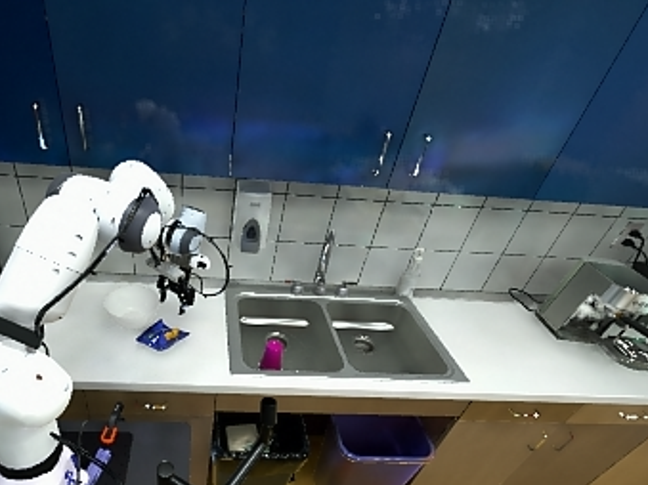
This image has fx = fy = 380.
<question>The cupboard door seen at <528, 4> — depth? Reply in plain English.</question>
<answer>It's roughly 1.11 metres from the lens.</answer>
<question>The spot at pixel <469, 186> — depth? Reply in plain English.</question>
<answer>It's roughly 1.29 metres from the lens.</answer>
<question>The spot at pixel <503, 233> — depth? Reply in plain English.</question>
<answer>It's roughly 1.90 metres from the lens.</answer>
<question>The spot at pixel <633, 199> — depth? Reply in plain English.</question>
<answer>It's roughly 1.47 metres from the lens.</answer>
<question>The spot at pixel <343, 153> — depth? Reply in plain English.</question>
<answer>It's roughly 1.14 metres from the lens.</answer>
